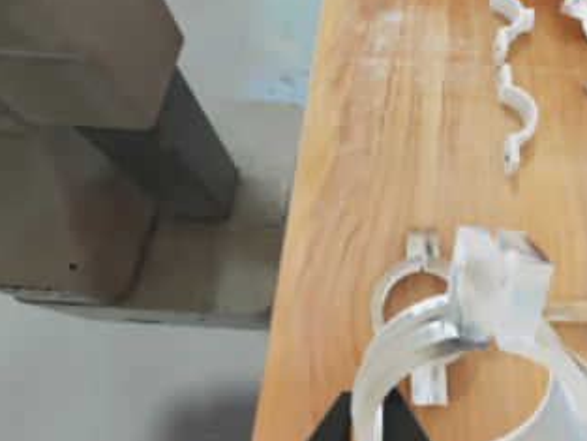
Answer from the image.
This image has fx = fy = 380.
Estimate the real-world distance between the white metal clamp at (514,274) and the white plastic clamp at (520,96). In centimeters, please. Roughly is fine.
23 centimeters.
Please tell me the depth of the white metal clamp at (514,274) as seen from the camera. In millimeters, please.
69 millimeters.
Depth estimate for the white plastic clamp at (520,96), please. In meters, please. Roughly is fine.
0.24 meters.
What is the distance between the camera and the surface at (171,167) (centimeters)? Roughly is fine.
66 centimeters.
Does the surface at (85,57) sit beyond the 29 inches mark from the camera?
No.
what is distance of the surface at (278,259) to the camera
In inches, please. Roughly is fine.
30 inches.
